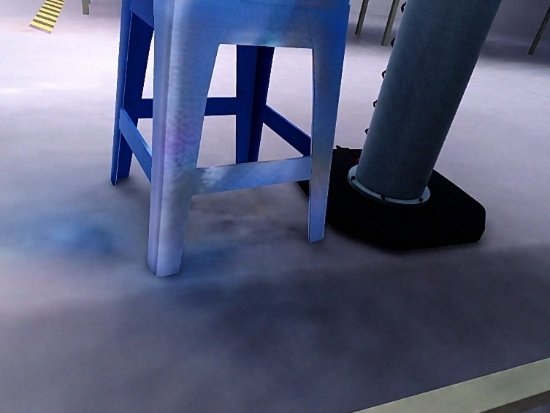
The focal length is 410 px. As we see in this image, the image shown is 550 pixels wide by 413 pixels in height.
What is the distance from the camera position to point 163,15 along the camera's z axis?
538 millimetres

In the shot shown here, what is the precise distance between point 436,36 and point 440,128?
7.59 inches

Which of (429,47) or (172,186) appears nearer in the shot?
(172,186)

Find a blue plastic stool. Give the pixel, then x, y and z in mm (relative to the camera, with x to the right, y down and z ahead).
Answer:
[185, 60], at (-120, -196, 544)

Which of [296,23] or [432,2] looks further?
[432,2]

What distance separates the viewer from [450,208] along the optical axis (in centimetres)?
100.2

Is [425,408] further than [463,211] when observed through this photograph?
No

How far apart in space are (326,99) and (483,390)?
1.597ft

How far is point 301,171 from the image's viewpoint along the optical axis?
73.9cm

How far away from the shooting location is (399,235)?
86.1 centimetres

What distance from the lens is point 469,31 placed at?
779mm

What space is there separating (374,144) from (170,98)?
544mm

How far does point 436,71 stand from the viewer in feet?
2.681

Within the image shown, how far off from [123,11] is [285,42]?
31.9 centimetres

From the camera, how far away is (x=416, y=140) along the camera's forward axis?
0.894 metres

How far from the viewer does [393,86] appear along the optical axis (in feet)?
2.883

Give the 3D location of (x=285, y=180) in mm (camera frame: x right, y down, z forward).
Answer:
(20, -47, 730)

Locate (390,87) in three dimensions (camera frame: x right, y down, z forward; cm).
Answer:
(25.2, -26.0, 88.7)
